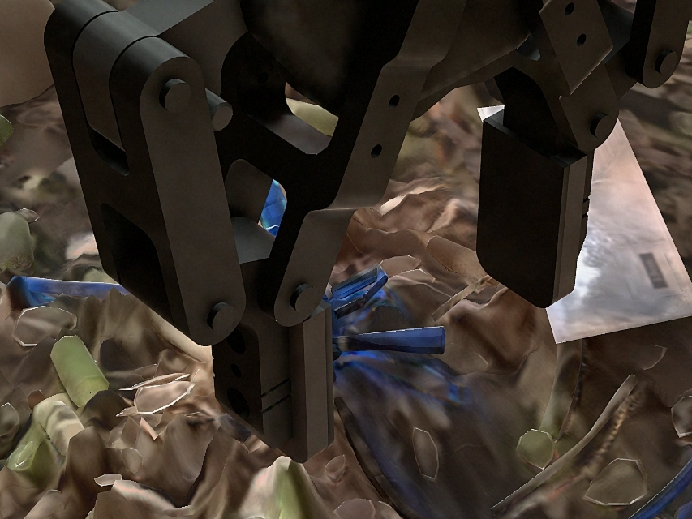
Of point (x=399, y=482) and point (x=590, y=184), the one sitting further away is point (x=399, y=482).
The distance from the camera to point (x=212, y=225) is 12.6 inches.
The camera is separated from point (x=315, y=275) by 13.6 inches.
